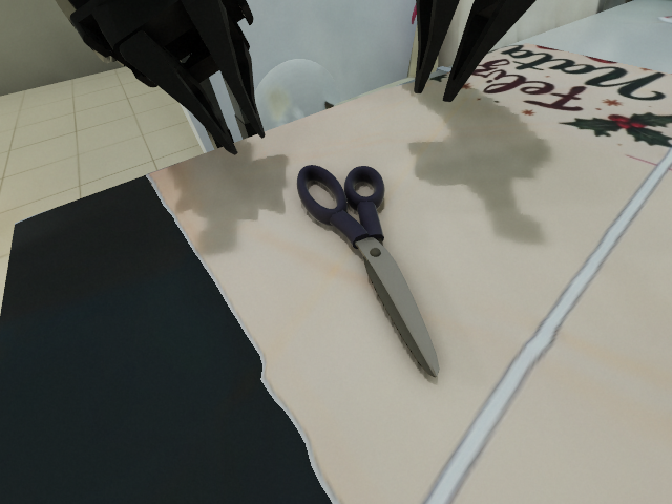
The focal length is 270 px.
- depth of the purple handled scissors seen at (400, 315): 16.1 cm.
- distance camera to pixel (284, 203): 24.4 cm.
- pixel (194, 164) depth: 29.2 cm.
- lens-to-pixel (636, 184) distance: 23.5 cm.
- pixel (414, 182) z-depth: 25.3 cm.
- pixel (522, 475) distance from lens: 12.0 cm.
